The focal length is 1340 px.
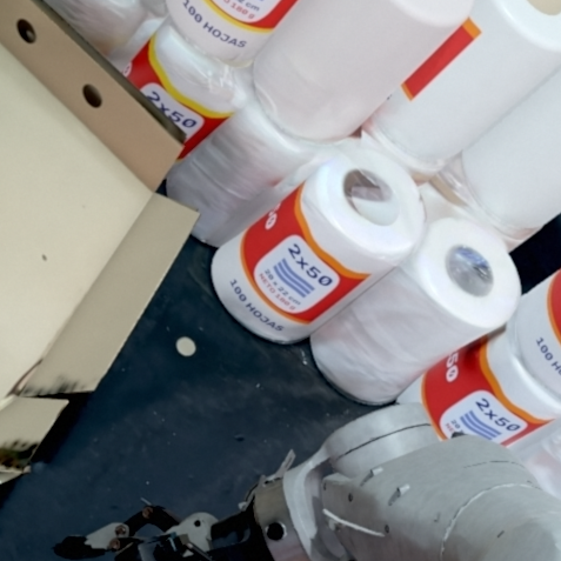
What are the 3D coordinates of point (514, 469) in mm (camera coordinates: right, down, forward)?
(136, 110, 764)

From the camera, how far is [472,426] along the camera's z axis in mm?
1213

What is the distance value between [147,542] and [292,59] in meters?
0.430

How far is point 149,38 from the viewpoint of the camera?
1162 mm

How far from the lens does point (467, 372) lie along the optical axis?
1.199 m

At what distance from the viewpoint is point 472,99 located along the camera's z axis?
3.680 ft

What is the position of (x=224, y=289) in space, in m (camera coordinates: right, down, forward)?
(-0.052, 0.009, 1.237)

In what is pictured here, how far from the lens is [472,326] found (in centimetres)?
114.5

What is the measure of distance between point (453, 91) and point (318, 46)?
0.133m

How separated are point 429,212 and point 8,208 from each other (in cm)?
40.5

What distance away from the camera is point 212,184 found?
120.8cm

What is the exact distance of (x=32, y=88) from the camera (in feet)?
3.581

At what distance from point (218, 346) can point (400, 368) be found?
16.8 cm

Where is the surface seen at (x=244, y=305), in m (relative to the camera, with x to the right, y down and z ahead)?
(-0.033, 0.023, 1.227)

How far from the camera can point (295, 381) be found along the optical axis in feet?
4.098

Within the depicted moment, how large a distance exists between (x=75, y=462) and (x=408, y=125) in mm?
404

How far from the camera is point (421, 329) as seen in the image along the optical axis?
3.836 feet
